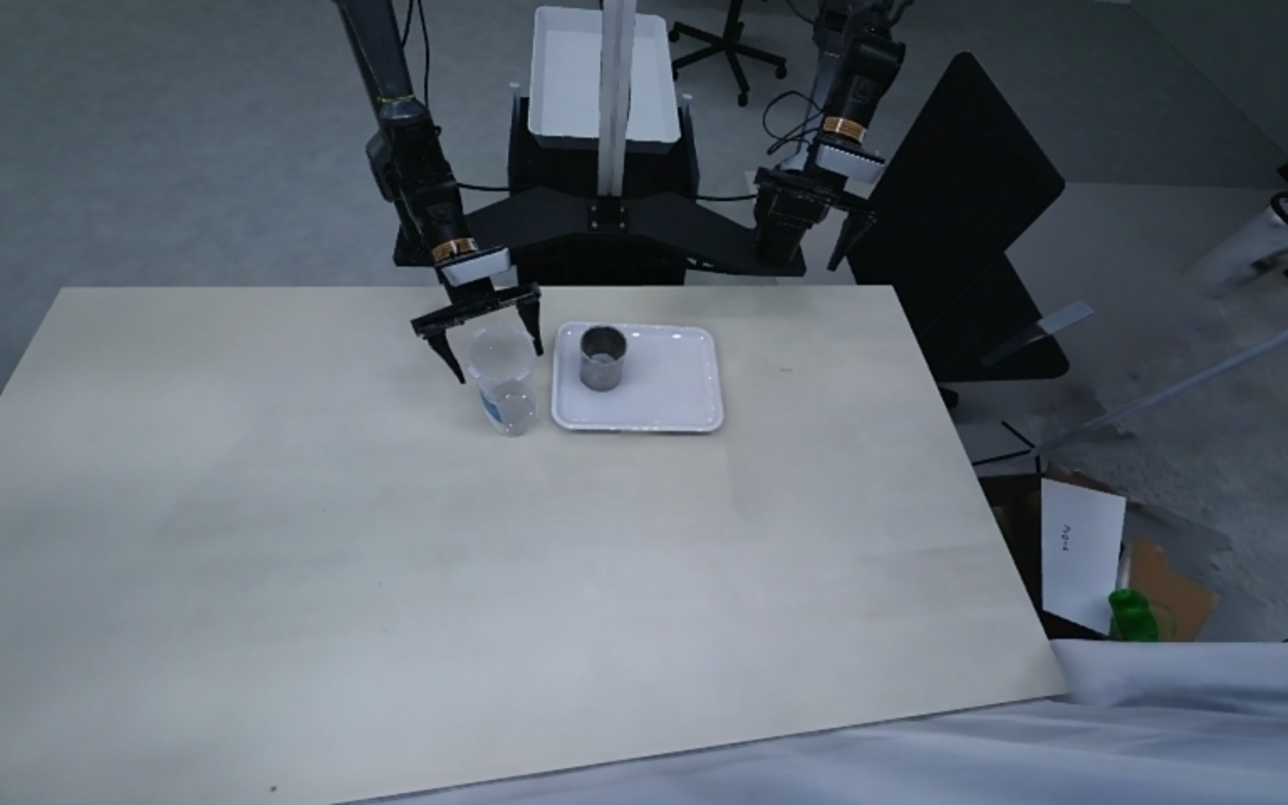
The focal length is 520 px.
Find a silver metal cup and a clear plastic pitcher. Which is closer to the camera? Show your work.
Silver metal cup: pixel (607, 358), depth ≈ 82.7 cm
Clear plastic pitcher: pixel (507, 342), depth ≈ 68.6 cm
Comparison: 68.6 < 82.7
Closer to the camera: clear plastic pitcher
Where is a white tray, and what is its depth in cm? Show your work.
Location: (663, 386)
Opposite edges: (553, 376), (719, 376)
Size in pixels = 719 - 553 = 166 px
Physical size ≈ 26.2 cm
Depth = focal length · physical size / size in pixels = 520 · 26.2 / 166 = 82.1 cm
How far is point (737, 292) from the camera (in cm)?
94.9
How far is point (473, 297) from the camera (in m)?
0.632
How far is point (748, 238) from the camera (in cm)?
96.2
